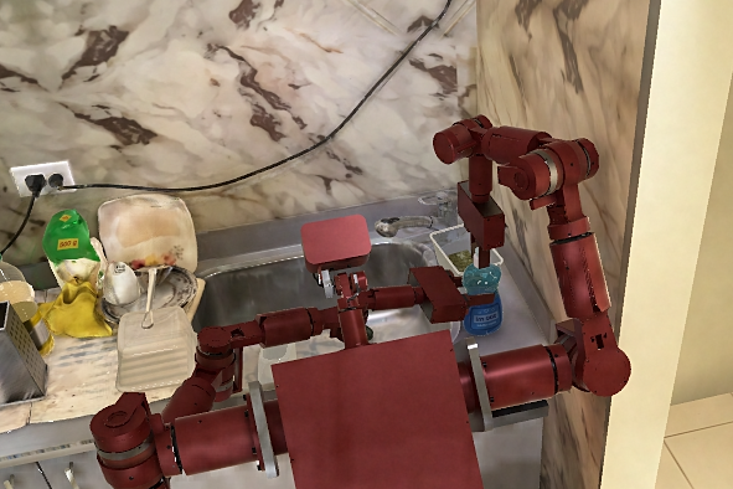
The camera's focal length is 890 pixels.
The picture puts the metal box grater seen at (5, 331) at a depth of 6ft.
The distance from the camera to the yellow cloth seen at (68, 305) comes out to 7ft.
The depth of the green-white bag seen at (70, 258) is 7ft.
